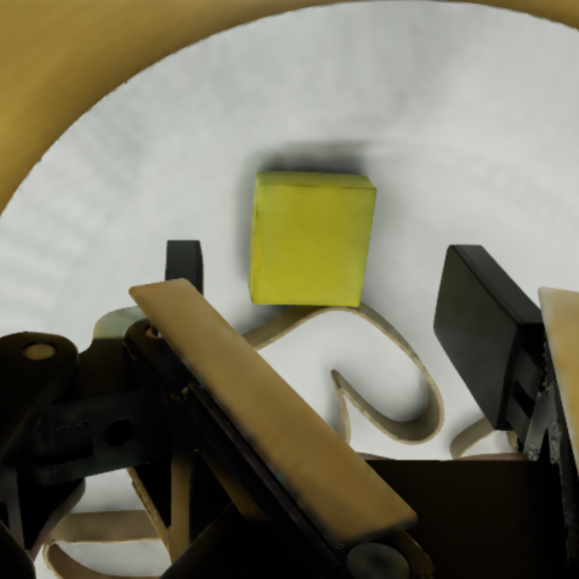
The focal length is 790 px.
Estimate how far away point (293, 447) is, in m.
0.086
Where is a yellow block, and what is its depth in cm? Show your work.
Pixel: (290, 215)
Edges: (308, 304), (315, 172)
Apparent size = √((315 - 308)² + (304 - 172)²) = 132 px
True size ≈ 3.4 cm
Depth = focal length × true size / apparent size = 790 × 3.4 / 132 = 20.3 cm
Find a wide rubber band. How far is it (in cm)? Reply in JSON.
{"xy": [290, 318], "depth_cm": 21.1}
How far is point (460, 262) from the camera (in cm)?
15.9
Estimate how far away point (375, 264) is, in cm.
21.4
